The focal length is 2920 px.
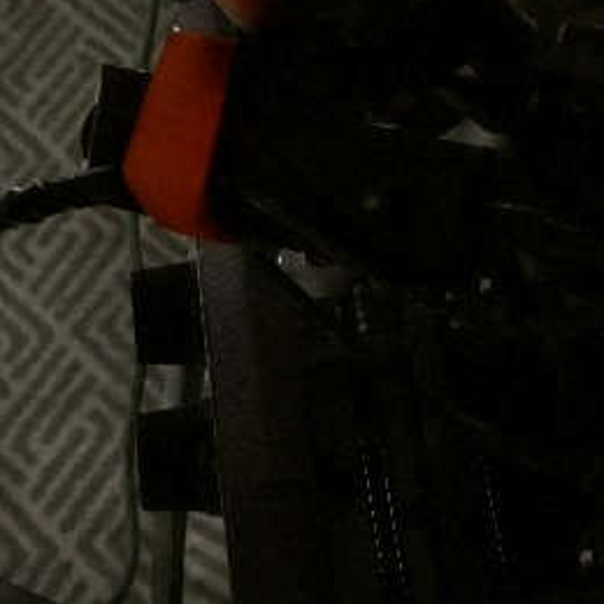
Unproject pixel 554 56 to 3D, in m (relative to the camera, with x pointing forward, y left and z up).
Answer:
(0.937, -0.081, 0.079)

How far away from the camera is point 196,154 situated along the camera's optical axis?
0.87 m

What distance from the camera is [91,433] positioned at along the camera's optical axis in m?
2.50

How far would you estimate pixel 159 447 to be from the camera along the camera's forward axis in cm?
119.4

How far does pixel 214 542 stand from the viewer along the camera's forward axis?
238.3cm

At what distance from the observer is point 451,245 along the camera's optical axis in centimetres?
84.4

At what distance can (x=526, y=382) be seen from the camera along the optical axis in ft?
3.83

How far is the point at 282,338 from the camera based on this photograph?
109.6 centimetres

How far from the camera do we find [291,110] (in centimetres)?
87.6

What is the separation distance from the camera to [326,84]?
0.88 metres

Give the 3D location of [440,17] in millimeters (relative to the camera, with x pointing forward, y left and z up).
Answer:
(893, -42, 87)

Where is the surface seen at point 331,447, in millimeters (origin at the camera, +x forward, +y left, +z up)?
(1100, -11, -55)
